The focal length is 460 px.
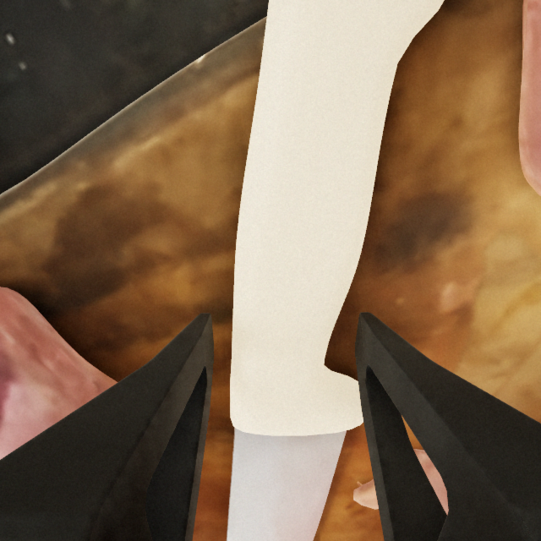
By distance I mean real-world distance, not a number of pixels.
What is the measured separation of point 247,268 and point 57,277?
2.41 inches

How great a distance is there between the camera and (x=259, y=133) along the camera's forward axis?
0.091m

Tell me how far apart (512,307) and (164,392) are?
103 mm

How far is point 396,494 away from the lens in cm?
10.0

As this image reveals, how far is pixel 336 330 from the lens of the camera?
0.450 feet

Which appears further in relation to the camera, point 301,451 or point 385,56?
point 301,451

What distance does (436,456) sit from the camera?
0.236ft

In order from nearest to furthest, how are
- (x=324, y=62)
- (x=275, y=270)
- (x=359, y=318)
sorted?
(x=324, y=62), (x=275, y=270), (x=359, y=318)

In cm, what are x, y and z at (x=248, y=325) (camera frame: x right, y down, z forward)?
(-0.5, 1.3, 11.3)

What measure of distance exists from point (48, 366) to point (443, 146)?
0.385 feet

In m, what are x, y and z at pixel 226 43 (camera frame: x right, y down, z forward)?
(-0.010, -0.051, 0.102)

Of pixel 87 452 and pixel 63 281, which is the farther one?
pixel 63 281

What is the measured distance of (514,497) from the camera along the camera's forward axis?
5.2 cm

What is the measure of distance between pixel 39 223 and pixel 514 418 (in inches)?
4.62

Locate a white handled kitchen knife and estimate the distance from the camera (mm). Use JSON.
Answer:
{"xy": [323, 189], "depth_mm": 94}

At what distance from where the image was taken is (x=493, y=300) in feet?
0.428

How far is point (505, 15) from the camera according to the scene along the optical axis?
0.314 feet

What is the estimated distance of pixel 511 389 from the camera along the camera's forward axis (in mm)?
147
